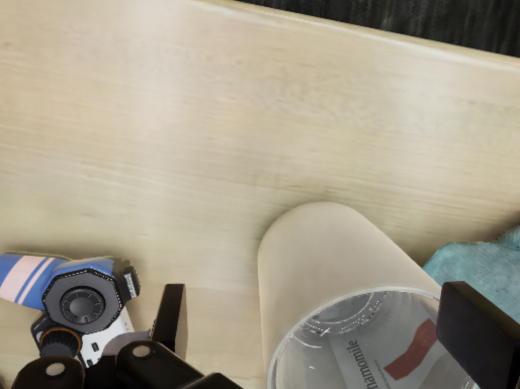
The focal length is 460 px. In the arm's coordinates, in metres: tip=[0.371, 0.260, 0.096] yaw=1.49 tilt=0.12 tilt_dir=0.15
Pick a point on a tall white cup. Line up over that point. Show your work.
Tall white cup: at (295, 270)
Spot straight below the gripper: (261, 170)
Gap right in the picture ≈ 0.008 m
Gap up in the picture ≈ -0.025 m
Picture right, in the arm's axes = (cos(yaw), sin(yaw)) = (cos(1.49), sin(1.49)) = (0.081, 0.997)
Picture up, in the arm's axes = (-sin(yaw), cos(yaw)) = (-0.997, 0.081)
Move = gap right × picture right + gap up × picture up = 0.008 × (0.081, 0.997) + (-0.025) × (-0.997, 0.081) = (0.026, 0.006) m
New position = tip + move = (0.371, 0.260) + (0.026, 0.006) = (0.397, 0.266) m
Distance to move = √(0.026² + 0.006²) = 0.027 m
Already lined up (within 0.02 m)? 0.027 ≥ 0.02, so no
